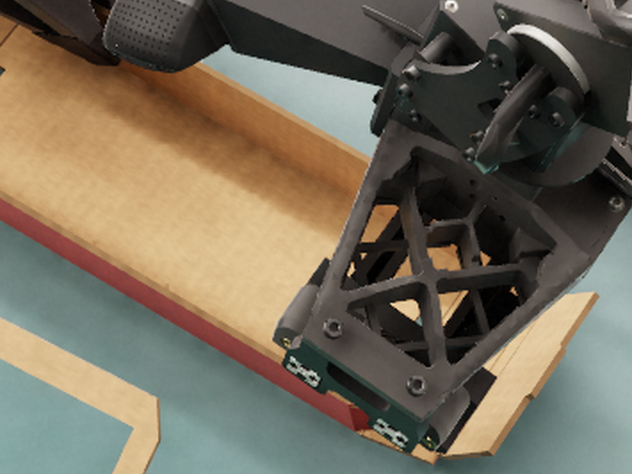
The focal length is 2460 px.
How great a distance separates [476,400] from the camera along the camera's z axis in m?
0.696

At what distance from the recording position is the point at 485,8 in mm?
624

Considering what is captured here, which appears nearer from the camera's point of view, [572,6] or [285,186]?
[572,6]

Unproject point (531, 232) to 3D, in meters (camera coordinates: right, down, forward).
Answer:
(0.059, -0.001, 0.675)

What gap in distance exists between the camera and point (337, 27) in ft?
2.147

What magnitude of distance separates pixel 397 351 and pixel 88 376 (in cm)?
9.5

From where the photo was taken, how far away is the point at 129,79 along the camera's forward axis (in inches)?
36.00

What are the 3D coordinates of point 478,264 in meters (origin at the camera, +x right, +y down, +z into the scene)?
(0.044, 0.008, 0.676)

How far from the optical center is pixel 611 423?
0.849m

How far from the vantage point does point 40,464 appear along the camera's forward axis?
0.850m

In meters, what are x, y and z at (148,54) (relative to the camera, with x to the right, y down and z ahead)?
(-0.044, -0.048, 0.650)

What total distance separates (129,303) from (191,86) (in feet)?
0.273

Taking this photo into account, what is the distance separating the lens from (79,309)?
2.875 ft

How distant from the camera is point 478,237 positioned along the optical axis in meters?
0.688

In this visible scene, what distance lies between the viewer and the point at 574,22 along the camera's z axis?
565mm

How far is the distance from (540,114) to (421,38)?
0.255 feet

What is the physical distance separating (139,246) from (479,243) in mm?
223

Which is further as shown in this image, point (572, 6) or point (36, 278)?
point (36, 278)

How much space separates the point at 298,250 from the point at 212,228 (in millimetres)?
32
